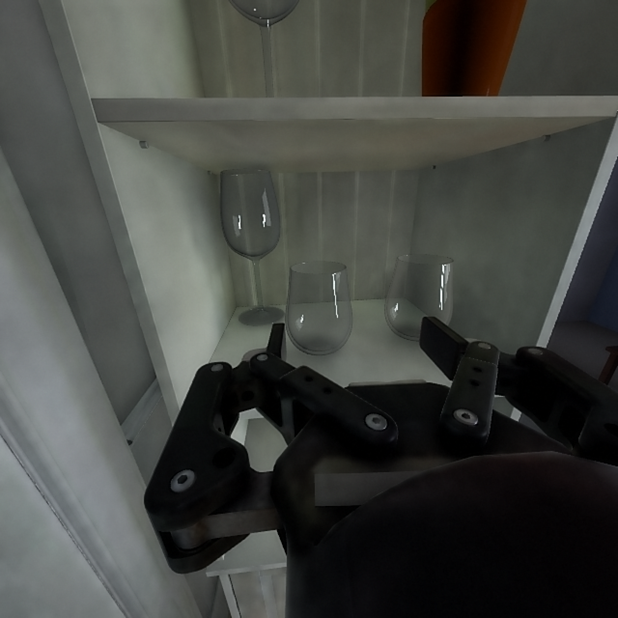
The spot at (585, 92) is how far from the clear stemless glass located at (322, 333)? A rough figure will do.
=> Approximately 30 cm
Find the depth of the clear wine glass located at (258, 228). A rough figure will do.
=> Approximately 36 cm
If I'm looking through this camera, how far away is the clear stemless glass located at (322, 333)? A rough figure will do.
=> Approximately 30 cm
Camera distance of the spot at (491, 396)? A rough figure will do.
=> Approximately 8 cm
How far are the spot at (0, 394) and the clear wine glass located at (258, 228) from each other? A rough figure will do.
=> Approximately 32 cm
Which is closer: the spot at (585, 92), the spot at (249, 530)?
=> The spot at (249, 530)
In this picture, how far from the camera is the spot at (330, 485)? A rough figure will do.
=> Approximately 6 cm
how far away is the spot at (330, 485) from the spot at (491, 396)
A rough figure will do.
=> Approximately 6 cm
